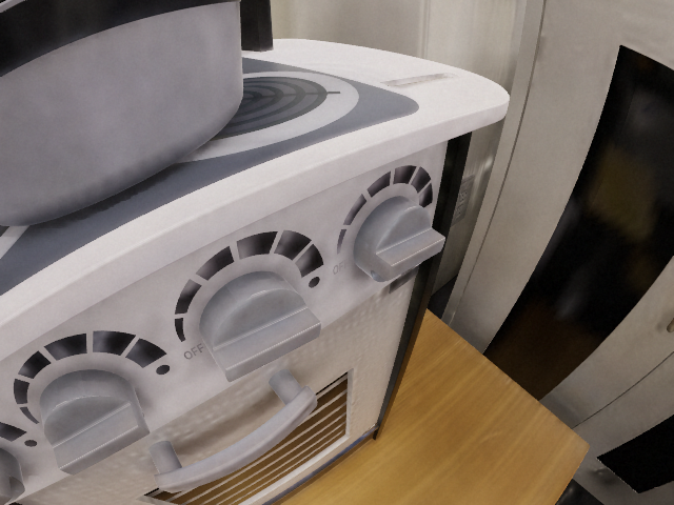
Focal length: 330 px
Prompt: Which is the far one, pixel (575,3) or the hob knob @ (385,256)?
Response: pixel (575,3)

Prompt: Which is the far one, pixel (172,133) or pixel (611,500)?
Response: pixel (611,500)

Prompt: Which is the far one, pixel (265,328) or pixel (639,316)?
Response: pixel (639,316)

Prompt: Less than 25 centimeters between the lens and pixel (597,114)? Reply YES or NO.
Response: NO

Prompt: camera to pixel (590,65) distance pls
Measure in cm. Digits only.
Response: 30.1

